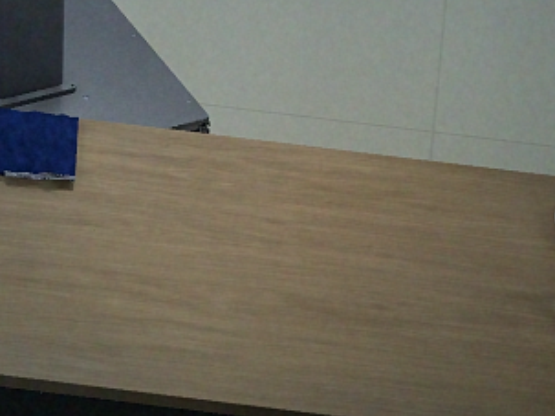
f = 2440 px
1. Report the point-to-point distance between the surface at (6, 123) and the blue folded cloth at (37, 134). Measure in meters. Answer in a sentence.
The distance from the surface at (6, 123) to the blue folded cloth at (37, 134) is 0.06 m.
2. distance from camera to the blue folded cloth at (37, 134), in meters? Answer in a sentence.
The range from the camera to the blue folded cloth at (37, 134) is 3.76 m.
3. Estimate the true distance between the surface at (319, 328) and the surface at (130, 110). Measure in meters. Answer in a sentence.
The estimated distance from the surface at (130, 110) to the surface at (319, 328) is 1.23 m.
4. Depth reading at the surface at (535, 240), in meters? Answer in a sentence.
The surface at (535, 240) appears at a camera distance of 3.66 m.
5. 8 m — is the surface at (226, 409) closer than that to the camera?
Yes.
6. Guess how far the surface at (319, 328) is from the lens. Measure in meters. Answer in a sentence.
As far as I can tell, the surface at (319, 328) is 3.46 m from the camera.
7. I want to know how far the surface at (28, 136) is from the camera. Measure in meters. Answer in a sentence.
From the viewpoint of this photo, the surface at (28, 136) is 3.76 m away.
